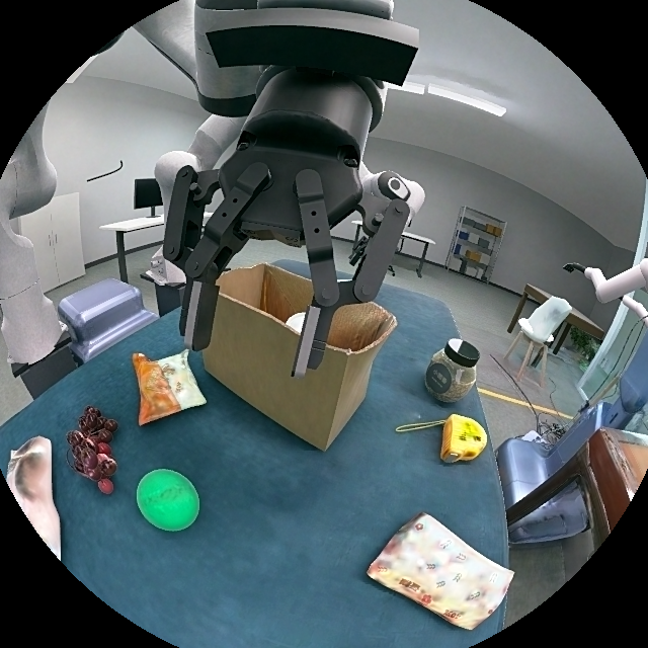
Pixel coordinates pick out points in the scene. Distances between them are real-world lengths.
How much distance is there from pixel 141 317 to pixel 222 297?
1.529ft

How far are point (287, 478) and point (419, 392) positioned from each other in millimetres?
278

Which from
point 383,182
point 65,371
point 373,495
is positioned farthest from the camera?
point 383,182

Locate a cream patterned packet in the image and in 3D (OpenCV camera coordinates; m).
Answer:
(425, 543), at (0.099, 0.213, 0.155)

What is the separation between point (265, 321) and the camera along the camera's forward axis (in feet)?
0.788

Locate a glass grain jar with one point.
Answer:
(452, 375)

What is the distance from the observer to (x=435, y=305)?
2.754 ft

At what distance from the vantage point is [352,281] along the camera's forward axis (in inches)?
4.75

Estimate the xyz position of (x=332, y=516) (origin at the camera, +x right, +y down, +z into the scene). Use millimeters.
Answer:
(9, 205, 203)

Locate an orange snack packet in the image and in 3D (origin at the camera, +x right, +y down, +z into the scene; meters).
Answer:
(175, 375), at (-0.219, 0.075, 0.310)

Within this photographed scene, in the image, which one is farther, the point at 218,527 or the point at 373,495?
the point at 373,495

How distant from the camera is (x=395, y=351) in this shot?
51.6cm

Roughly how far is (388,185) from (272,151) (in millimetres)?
605

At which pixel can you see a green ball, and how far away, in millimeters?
(179,510), 138 millimeters

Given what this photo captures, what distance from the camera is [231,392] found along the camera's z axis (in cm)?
34.0

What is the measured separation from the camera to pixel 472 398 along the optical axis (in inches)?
15.95

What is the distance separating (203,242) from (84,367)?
42.7cm

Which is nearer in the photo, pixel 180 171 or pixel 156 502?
pixel 180 171

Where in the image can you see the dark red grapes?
[89,447]

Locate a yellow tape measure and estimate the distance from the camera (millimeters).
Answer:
(466, 432), 287 millimeters

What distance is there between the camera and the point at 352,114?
0.310 ft

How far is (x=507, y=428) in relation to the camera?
4.116 feet

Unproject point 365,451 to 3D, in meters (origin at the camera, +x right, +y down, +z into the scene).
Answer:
(0.054, 0.167, 0.288)
